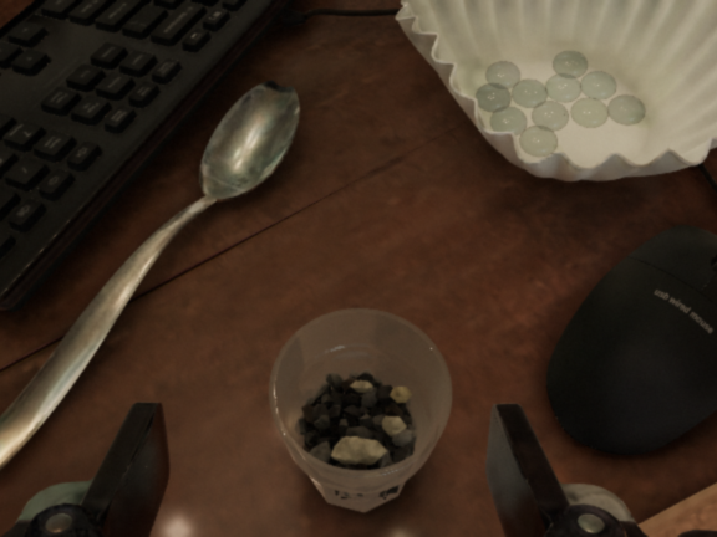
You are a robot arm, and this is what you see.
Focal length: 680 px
Find the distance between the gravel stone at (305, 429) and the small translucent cup at (390, 337). (in m) A rough figure will do. Answer: 0.04
Measure how much further back the glass drop at (565, 93) is relative to the small translucent cup at (390, 337). (in m) A rough figure will do. Answer: 0.13
Roughly how far is the silver spoon at (254, 134) from the point at (410, 292) in the actual scene? (in m) A rough figure will do. Answer: 0.11
The black computer mouse at (680, 338) is how far from the camera? (in m) A rough figure will do. Answer: 0.24
